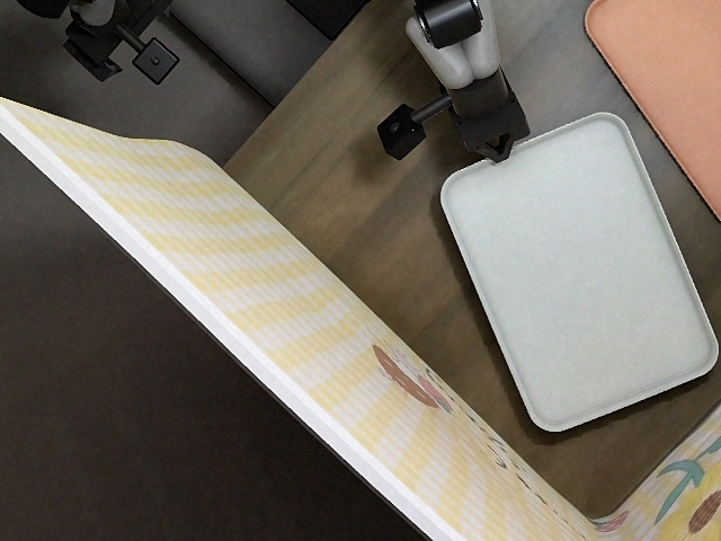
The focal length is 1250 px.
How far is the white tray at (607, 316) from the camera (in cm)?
136.0
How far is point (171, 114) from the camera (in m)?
2.210
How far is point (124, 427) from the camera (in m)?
2.223
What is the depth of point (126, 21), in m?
1.499
